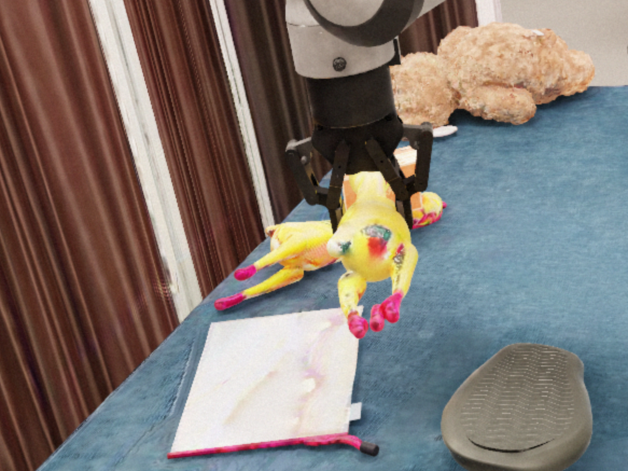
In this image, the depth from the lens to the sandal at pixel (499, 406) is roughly 813 mm.
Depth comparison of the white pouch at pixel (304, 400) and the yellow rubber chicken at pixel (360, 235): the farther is the white pouch.
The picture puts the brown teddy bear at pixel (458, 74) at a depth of 1594 mm.
